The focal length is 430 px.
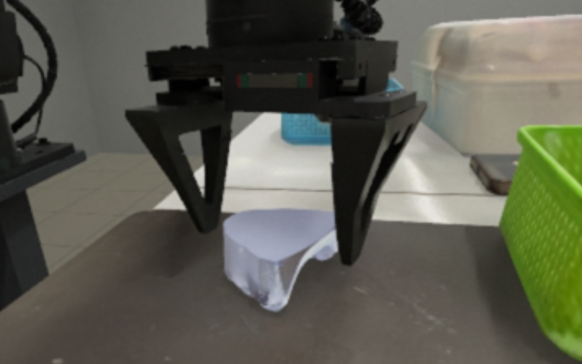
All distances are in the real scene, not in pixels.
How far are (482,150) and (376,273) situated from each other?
10.33 inches

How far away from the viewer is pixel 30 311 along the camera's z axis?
20.1 centimetres

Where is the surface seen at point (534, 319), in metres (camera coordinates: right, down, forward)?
(0.107, 0.062, 0.199)

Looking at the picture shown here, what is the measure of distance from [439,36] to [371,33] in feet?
1.18

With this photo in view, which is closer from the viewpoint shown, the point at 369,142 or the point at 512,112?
the point at 369,142

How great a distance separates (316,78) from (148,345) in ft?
0.43

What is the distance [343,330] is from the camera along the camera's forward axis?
7.46 inches

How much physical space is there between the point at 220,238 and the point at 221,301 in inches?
2.97

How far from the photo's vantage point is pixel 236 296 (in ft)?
0.70

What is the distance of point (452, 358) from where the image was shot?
0.17 metres

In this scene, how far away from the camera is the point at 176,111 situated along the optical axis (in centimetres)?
21.8

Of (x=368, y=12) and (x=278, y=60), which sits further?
(x=368, y=12)

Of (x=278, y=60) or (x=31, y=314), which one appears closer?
(x=278, y=60)

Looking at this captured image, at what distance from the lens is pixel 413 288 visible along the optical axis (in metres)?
0.22

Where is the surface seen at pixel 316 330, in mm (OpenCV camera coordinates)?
(11, 67, 189)

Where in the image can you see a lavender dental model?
[257,239]

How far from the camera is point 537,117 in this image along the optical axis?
43.2cm

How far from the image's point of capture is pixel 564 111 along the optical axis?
0.43 meters
